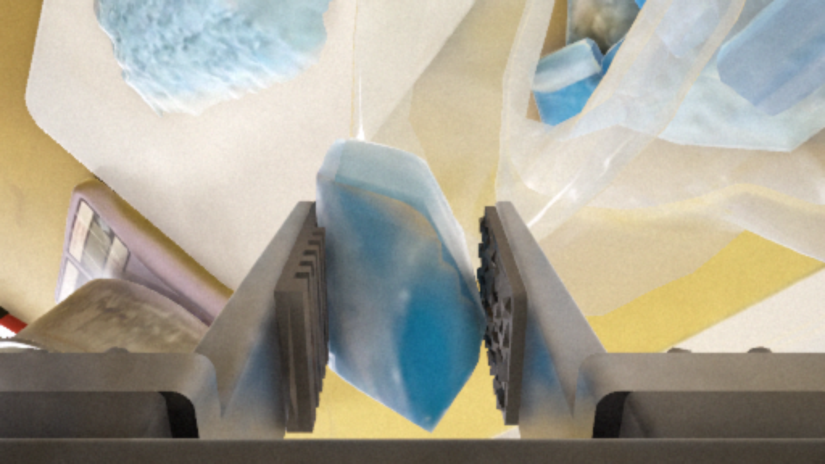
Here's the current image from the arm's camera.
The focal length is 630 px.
Let me know the length of the blue wax chunk at (374, 215). Answer in a sentence. Answer: The longest measurement of the blue wax chunk at (374, 215) is around 0.054 m.
gripper aperture needed for the blue wax chunk at (374, 215)? Answer in a sentence. Answer: For the blue wax chunk at (374, 215), the width is 0.028 m.
